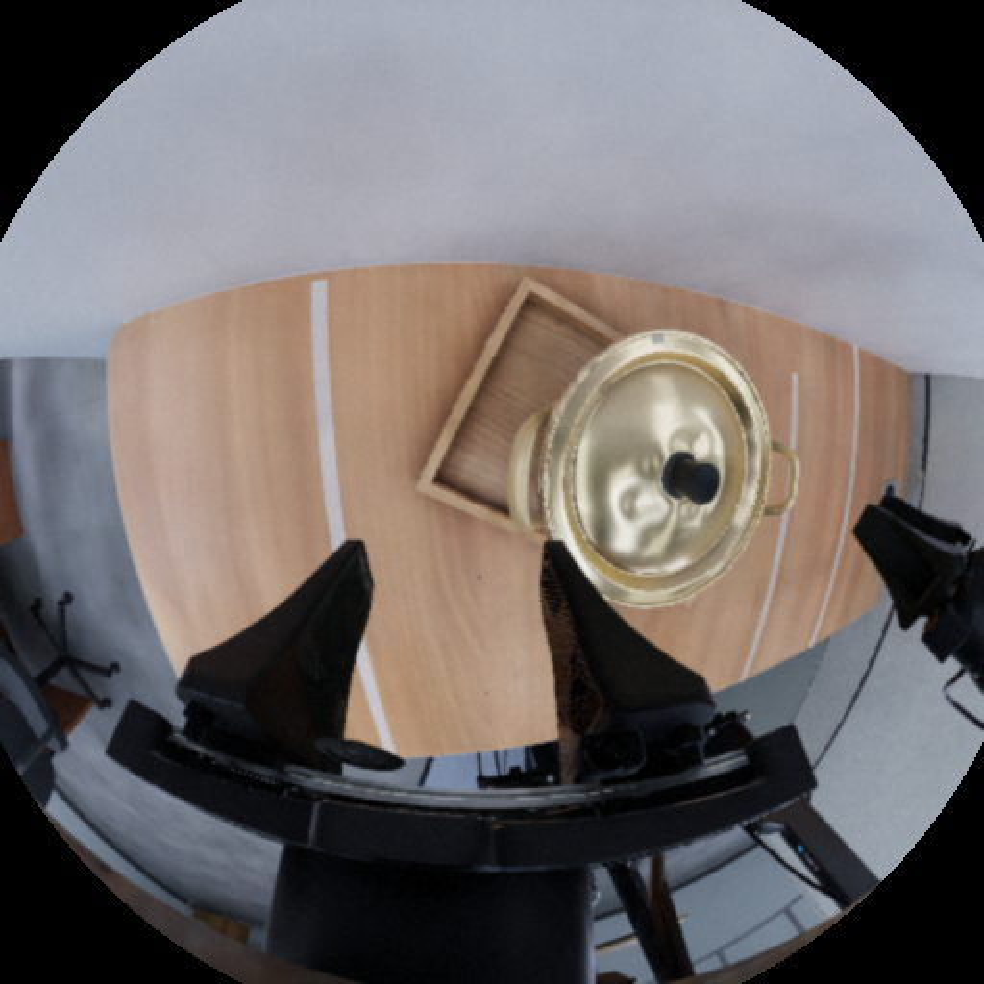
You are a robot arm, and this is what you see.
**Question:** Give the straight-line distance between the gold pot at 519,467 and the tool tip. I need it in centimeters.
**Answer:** 6.0 centimeters

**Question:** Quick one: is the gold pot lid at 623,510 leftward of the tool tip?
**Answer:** no

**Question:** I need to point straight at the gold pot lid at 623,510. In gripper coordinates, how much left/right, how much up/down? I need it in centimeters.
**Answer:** right 8.5 centimeters, down 3.1 centimeters

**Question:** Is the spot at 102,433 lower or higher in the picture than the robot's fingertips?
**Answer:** higher

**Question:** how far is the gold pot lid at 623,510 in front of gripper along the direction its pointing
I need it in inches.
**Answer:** 2.9 inches

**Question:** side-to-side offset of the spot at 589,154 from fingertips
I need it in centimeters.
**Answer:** right 5.0 centimeters

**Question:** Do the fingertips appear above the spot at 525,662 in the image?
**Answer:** yes

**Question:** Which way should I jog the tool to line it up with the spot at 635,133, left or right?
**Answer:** right

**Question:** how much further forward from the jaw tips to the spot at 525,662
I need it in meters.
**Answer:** 0.095 meters

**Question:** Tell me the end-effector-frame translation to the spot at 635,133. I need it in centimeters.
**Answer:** right 6.3 centimeters, up 14.8 centimeters, forward 4.7 centimeters

